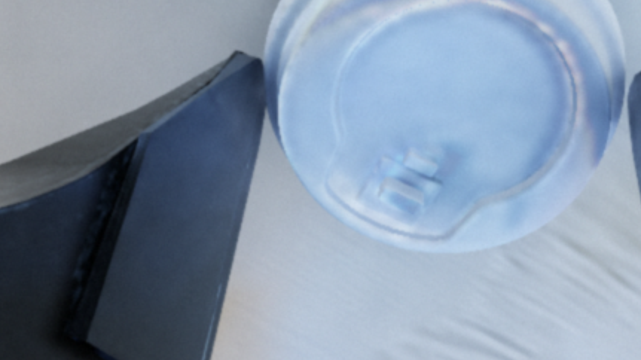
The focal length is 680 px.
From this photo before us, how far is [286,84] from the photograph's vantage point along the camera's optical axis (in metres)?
0.135

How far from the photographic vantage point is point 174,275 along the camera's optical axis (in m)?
0.115

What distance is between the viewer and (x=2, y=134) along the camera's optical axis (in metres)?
0.216

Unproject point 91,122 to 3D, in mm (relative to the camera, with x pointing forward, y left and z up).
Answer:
(208, 63, 18)

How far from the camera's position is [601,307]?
22.3 centimetres

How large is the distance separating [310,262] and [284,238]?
1.2 cm

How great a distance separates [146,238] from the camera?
103mm

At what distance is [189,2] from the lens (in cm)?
17.9

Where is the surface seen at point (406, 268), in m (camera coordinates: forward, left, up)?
(0.225, -0.029, -0.028)

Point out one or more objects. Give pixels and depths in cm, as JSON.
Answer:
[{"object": "lid", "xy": [394, 51], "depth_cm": 13.0}]

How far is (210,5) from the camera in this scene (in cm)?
17.9

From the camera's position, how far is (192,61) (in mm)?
190
